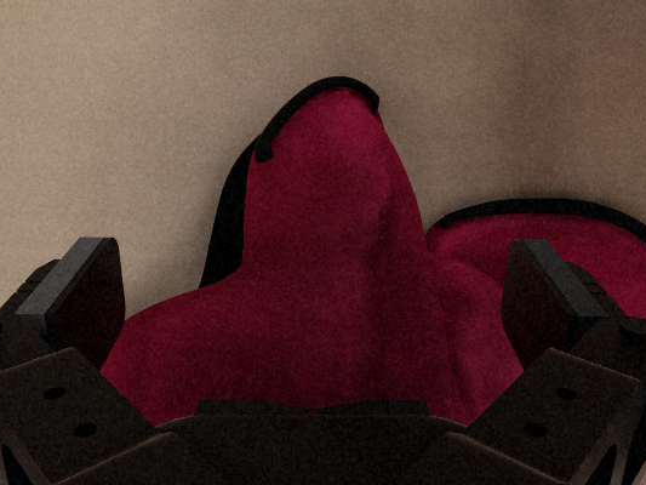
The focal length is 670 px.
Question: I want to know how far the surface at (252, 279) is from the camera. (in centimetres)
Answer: Approx. 14.3cm

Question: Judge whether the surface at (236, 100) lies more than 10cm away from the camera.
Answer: Yep

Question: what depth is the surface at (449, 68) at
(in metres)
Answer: Approx. 0.221m

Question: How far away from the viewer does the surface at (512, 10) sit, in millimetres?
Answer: Approx. 221mm

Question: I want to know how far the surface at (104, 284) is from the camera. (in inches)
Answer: Approx. 5.4in

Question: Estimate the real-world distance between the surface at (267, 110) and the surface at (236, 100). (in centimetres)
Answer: Approx. 1.1cm

